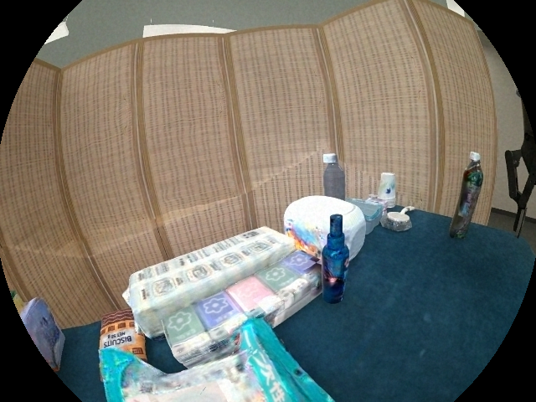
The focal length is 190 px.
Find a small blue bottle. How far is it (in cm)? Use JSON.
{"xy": [335, 259], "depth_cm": 23.2}
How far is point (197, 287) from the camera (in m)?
0.236
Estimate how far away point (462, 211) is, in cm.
30.2
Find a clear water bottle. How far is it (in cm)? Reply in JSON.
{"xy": [337, 177], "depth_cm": 38.5}
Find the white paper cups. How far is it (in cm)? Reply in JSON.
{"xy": [389, 185], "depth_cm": 58.0}
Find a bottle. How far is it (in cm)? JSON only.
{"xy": [459, 230], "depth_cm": 31.8}
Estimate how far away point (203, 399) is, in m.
0.094
